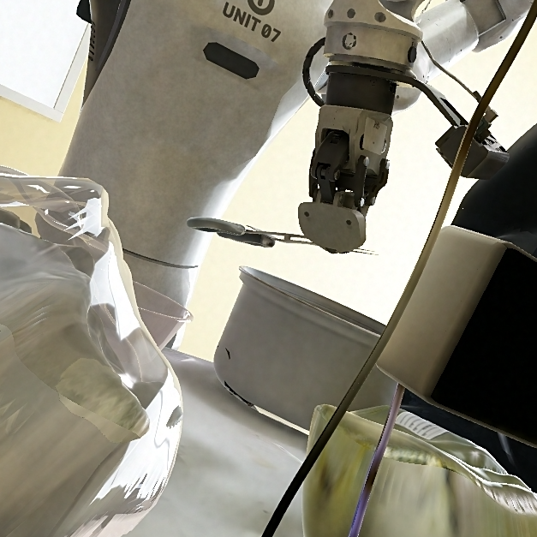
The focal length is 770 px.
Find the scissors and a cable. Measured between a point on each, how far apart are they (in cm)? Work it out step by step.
Scissors: pixel (215, 224), depth ≈ 70.2 cm
Cable: pixel (452, 180), depth ≈ 31.2 cm
Difference across the image ≈ 15.7 cm
Depth difference = 70.2 − 31.2 = 39.0 cm
Total distance = √(difference across the image² + depth difference²) = √(15.7² + 39.0²) = 42.0 cm
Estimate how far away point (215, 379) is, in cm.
89.4
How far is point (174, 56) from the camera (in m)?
0.884
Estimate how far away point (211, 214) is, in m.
1.029
